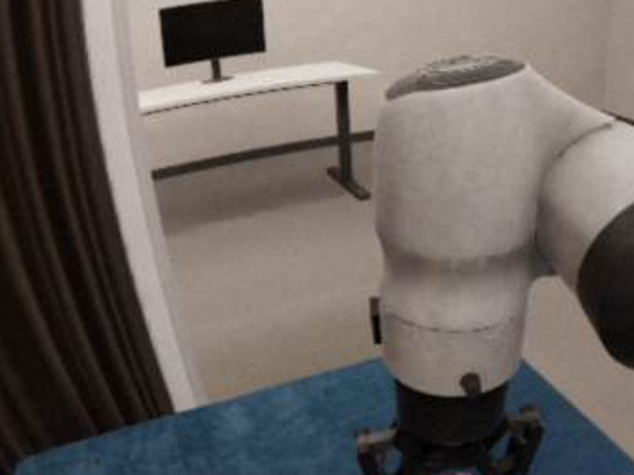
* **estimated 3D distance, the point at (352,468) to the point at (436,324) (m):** 0.27
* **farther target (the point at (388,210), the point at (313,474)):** point at (313,474)
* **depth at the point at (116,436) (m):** 0.56
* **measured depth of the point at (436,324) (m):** 0.28
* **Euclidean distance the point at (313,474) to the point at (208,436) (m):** 0.13
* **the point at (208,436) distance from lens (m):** 0.55
